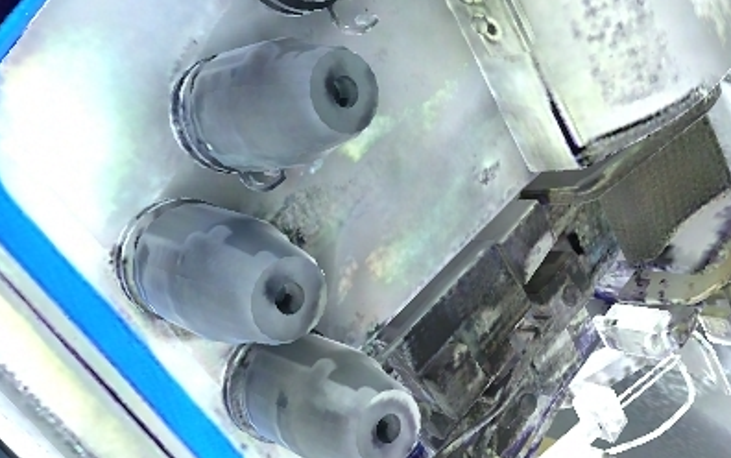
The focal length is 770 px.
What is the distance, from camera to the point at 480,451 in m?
0.192

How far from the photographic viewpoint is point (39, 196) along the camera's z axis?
14.6cm

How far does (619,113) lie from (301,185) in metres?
0.080

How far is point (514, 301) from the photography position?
0.194 metres

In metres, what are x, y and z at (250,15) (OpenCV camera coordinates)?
(-0.023, -0.043, 0.161)

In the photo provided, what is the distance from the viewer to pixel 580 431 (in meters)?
0.216

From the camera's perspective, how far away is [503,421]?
7.84 inches

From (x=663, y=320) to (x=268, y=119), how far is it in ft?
0.433

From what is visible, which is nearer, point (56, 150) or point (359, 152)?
point (56, 150)

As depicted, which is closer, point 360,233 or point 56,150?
point 56,150

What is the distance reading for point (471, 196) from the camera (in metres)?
0.195

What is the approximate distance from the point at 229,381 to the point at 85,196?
4.5 centimetres

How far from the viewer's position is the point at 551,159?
0.645 feet

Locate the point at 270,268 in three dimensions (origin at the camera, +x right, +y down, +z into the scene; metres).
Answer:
(-0.014, 0.006, 0.121)

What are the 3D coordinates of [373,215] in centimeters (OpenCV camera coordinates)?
(0.2, -0.3, 18.0)

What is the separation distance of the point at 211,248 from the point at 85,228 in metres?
0.034

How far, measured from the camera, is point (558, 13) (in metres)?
0.175

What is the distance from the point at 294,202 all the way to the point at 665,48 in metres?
0.096

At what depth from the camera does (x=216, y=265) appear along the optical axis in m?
0.126

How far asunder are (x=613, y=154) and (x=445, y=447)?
0.280 ft
